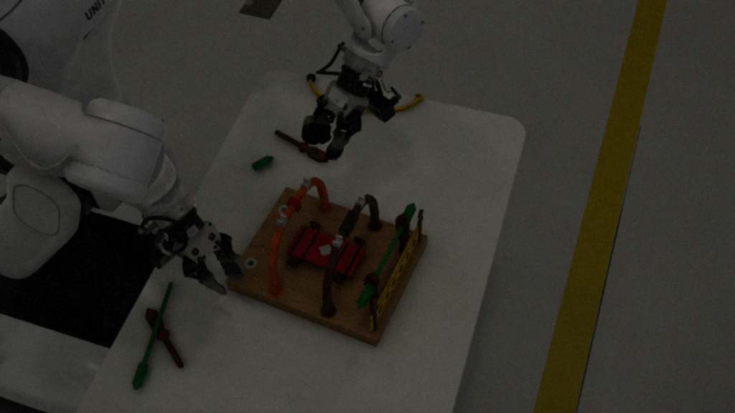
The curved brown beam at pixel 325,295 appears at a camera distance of 1.42 m.
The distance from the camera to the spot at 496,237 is 1.59 m.
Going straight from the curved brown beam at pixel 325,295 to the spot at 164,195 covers 0.31 m.
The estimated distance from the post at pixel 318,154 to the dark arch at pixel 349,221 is 0.34 m.
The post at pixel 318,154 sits 1.71 m from the camera.
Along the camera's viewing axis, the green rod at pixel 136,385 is 1.41 m out.
